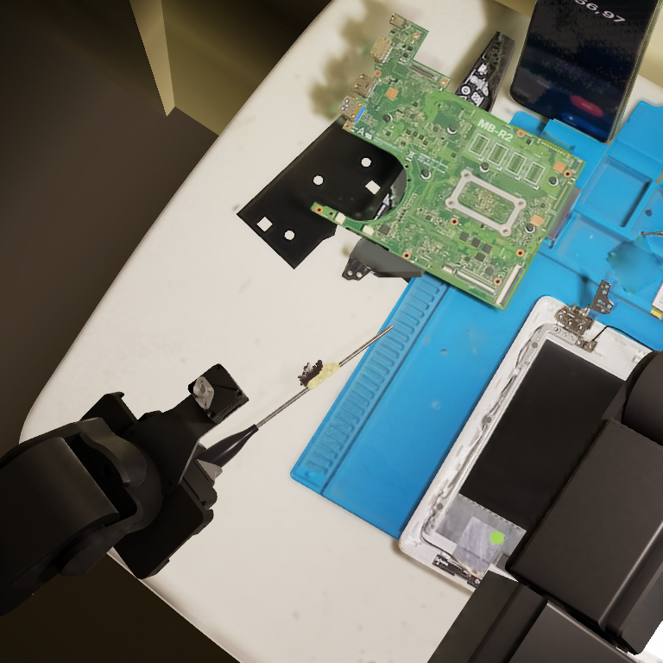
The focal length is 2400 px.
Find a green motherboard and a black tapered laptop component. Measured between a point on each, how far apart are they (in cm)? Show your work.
Green motherboard: pixel (464, 204), depth ≈ 160.4 cm
Black tapered laptop component: pixel (483, 74), depth ≈ 164.0 cm
Gap across the image ≈ 9.2 cm
Depth gap = 164.0 − 160.4 = 3.6 cm
Straight-line distance = √(gap across the image² + depth gap²) = √(9.2² + 3.6²) = 9.9 cm
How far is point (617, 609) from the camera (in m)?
1.26
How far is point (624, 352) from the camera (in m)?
1.59
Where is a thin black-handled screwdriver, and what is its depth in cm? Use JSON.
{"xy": [218, 457], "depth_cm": 156.1}
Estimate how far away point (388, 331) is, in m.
1.58
